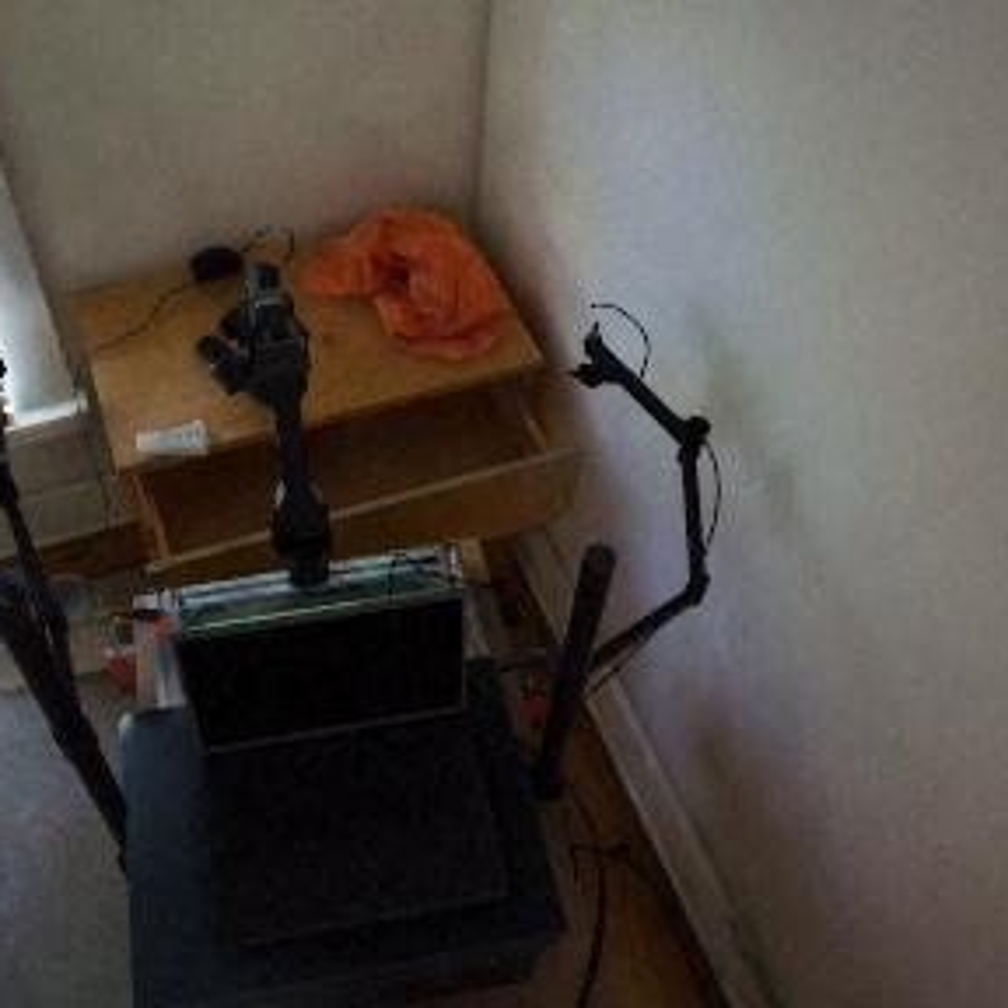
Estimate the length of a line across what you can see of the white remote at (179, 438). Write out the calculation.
Physical size ≈ 11.9 cm
Edge pixels: (136, 441), (205, 437)
Size in pixels = √((205 - 136)² + (441 - 437)²) = 69 px
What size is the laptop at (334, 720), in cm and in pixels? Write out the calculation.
Physical size ≈ 37.5 cm
Edge pixels: (317, 609), (366, 923)
Size in pixels = √((366 - 317)² + (923 - 609)²) = 318 px
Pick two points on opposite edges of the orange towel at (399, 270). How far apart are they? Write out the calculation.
Physical size ≈ 37.8 cm
Edge pixels: (341, 238), (507, 330)
Size in pixels = √((507 - 341)² + (330 - 238)²) = 190 px
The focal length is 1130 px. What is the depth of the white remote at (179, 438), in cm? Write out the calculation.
Distance from the camera = focal length · physical size / size in pixels = 1130 · 11.9 / 69 = 194.9 cm
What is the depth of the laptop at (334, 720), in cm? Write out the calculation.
Distance from the camera = focal length · physical size / size in pixels = 1130 · 37.5 / 318 = 133.3 cm
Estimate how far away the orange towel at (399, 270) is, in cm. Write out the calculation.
Distance from the camera = focal length · physical size / size in pixels = 1130 · 37.8 / 190 = 224.8 cm
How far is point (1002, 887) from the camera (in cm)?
130.1
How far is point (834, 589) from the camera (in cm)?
148.0
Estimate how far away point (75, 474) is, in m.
2.662
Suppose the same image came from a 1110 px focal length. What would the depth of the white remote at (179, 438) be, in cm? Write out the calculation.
Distance from the camera = focal length · physical size / size in pixels = 1110 · 11.9 / 69 = 191.4 cm
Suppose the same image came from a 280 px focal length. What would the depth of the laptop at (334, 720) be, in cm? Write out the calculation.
Distance from the camera = focal length · physical size / size in pixels = 280 · 37.5 / 318 = 33.0 cm
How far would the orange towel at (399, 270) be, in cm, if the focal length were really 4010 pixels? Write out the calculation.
Distance from the camera = focal length · physical size / size in pixels = 4010 · 37.8 / 190 = 797.8 cm
